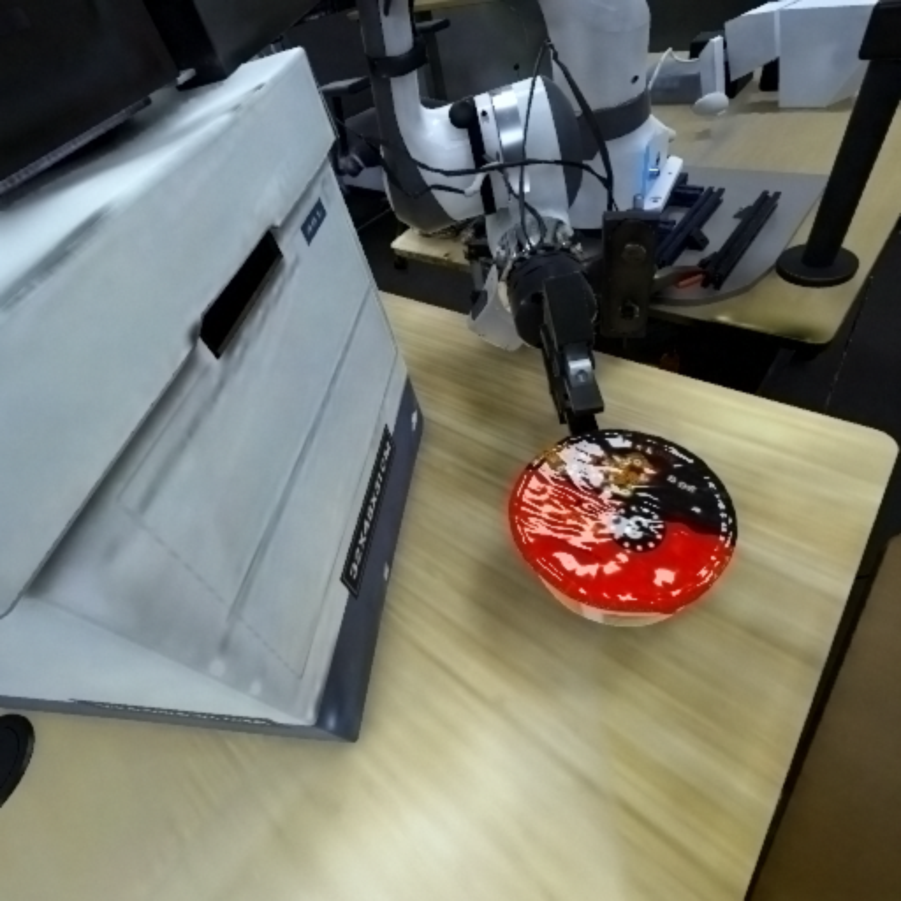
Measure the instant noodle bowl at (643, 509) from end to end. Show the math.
Actual size ≈ 14.0 cm
Endpoints: (559, 440), (689, 603)
Size in the image = √((689 - 559)² + (603 - 440)²) = 208 px
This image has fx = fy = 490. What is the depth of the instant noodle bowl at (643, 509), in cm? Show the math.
Depth = focal length · actual size / size in the image = 490 · 14.0 / 208 = 33.0 cm
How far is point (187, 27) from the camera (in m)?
0.271
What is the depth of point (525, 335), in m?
0.454
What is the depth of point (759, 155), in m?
0.799
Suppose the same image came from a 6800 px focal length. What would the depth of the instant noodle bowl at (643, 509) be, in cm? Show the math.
Depth = focal length · actual size / size in the image = 6800 · 14.0 / 208 = 457.7 cm
